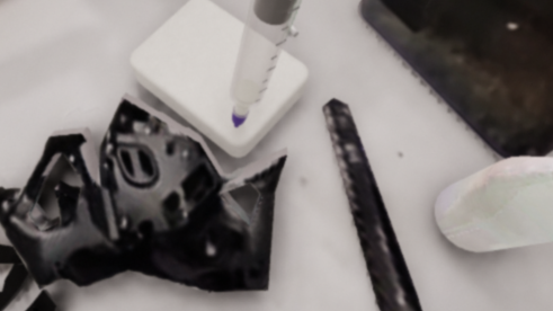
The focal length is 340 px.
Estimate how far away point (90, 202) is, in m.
0.121
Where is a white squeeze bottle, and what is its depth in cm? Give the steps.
Position in the image: (514, 193)
Edges: (507, 157), (521, 245)
Size in pixels = sqrt((521 - 507)^2 + (245 - 157)^2) = 89 px
True size: about 2.8 cm
Distance = focal length * true size / size in pixels = 340 * 2.8 / 89 = 10.7 cm
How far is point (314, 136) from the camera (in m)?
0.149
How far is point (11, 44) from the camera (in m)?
0.168
